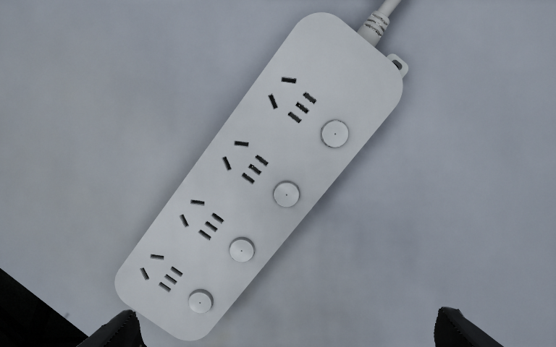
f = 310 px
What is the distance between the camera and the white power strip at (x=182, y=256), in m? A rough figure will do. 0.18
Depth comparison between the spot at (x=43, y=163) and the spot at (x=302, y=87): which is farther? spot at (x=43, y=163)
Looking at this photo, what's the depth of the white power cord at (x=386, y=5), in m? A rough figure will do. 0.16
